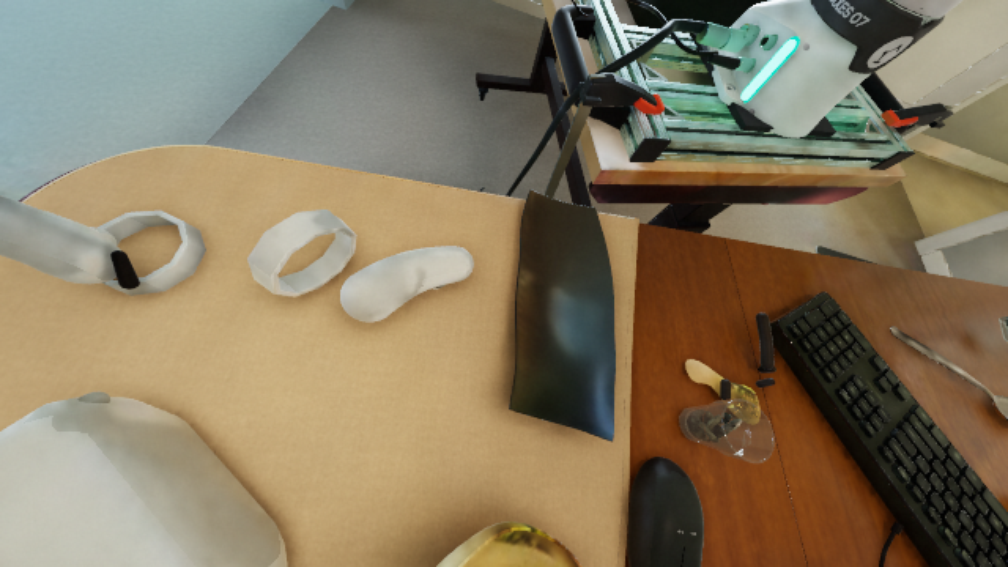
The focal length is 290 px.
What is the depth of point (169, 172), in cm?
31.9
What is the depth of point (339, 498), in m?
0.24
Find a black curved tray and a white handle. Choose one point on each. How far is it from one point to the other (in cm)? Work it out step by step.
Black curved tray: at (563, 334), depth ≈ 31.3 cm
White handle: at (391, 277), depth ≈ 26.6 cm
Gap across the image ≈ 17.6 cm
Depth gap = 31.3 - 26.6 = 4.7 cm
Straight-line distance = √(gap across the image² + depth gap²) = √(17.6² + 4.7²) = 18.2 cm
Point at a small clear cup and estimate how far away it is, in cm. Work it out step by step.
Location: (753, 449)
Opposite edges: (720, 451), (737, 398)
Span in the image = √((737 - 720)² + (451 - 398)²) = 56 px
Actual span ≈ 5.1 cm
Distance = focal length · actual span / span in the image = 290 · 5.1 / 56 = 26.4 cm
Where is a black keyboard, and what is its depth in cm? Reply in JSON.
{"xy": [816, 334], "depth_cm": 36.5}
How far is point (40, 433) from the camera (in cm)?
16.1
